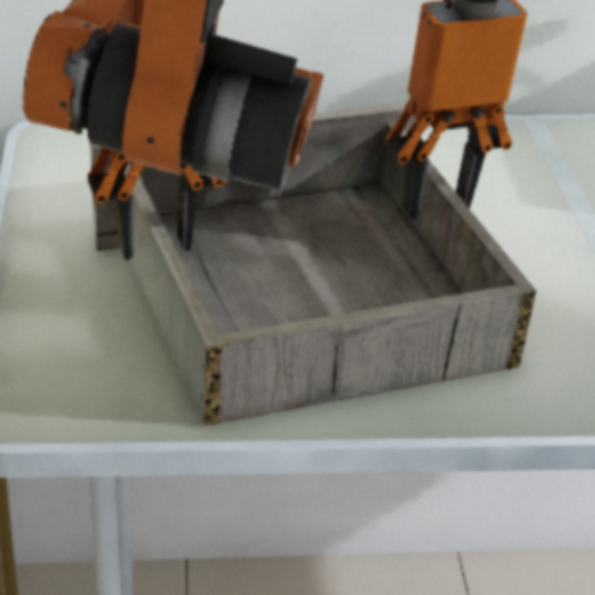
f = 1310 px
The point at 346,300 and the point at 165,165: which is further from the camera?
the point at 346,300
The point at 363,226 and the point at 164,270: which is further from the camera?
the point at 363,226
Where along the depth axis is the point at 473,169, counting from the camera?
119.5 cm
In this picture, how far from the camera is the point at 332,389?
107.1 cm
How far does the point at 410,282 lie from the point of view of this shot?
119.7 cm
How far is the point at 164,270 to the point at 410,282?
23.6 cm
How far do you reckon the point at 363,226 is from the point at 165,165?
61.5 cm
